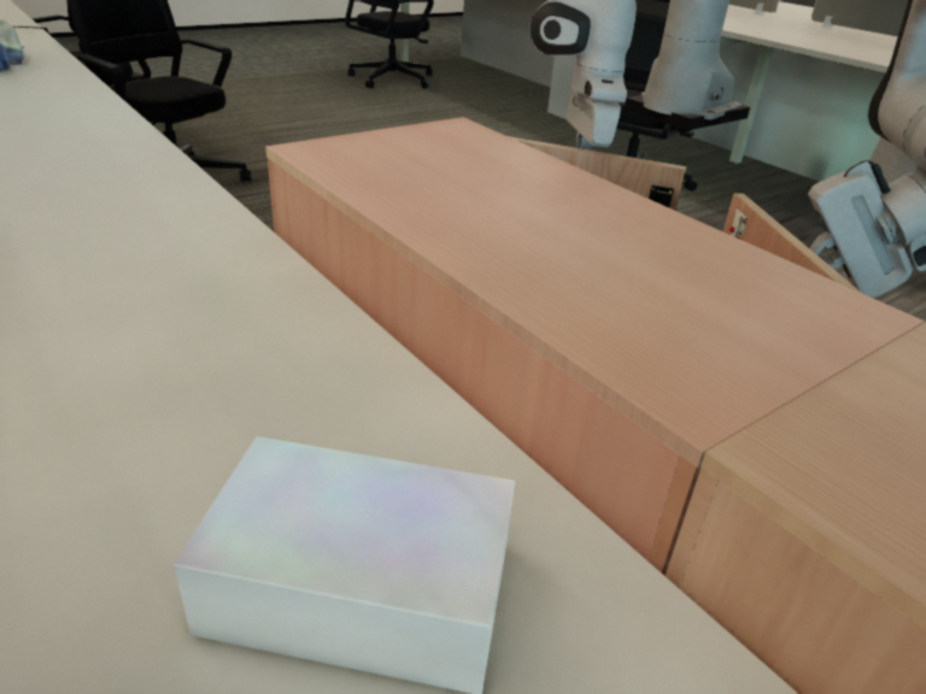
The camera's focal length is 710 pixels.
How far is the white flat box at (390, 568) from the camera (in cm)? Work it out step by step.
True size: about 24.8 cm
Opposite edges: (191, 535), (499, 587)
Size in pixels = sqrt((499 - 191)^2 + (587 - 535)^2) = 312 px
Depth = focal length * true size / size in pixels = 710 * 24.8 / 312 = 56.4 cm
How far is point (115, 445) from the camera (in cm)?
77.7
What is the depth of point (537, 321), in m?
0.763
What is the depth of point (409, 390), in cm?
89.1
